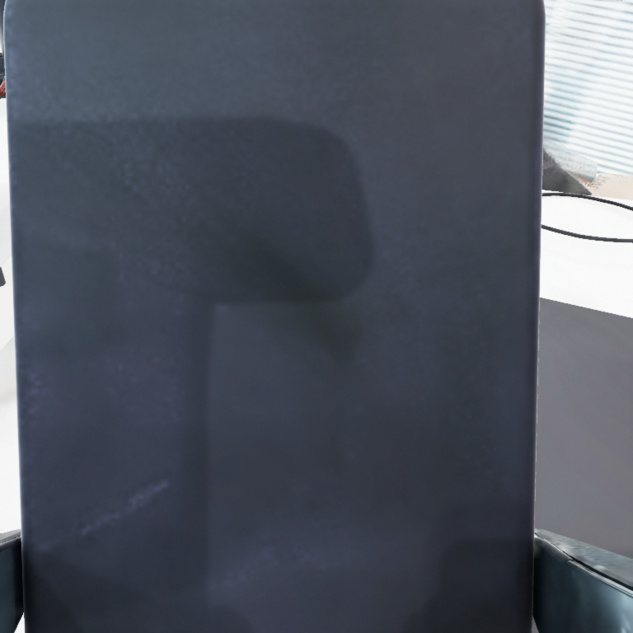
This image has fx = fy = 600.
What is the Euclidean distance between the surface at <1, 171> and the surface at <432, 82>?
32.0 cm
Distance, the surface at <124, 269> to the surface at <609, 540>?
22.5 cm
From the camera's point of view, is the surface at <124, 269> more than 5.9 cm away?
yes
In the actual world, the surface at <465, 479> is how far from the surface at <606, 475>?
20.3 cm
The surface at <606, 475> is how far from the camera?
26.1 cm
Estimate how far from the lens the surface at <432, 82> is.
8.8 cm
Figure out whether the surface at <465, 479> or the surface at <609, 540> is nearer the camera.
the surface at <465, 479>
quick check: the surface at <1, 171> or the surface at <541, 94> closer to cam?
the surface at <541, 94>
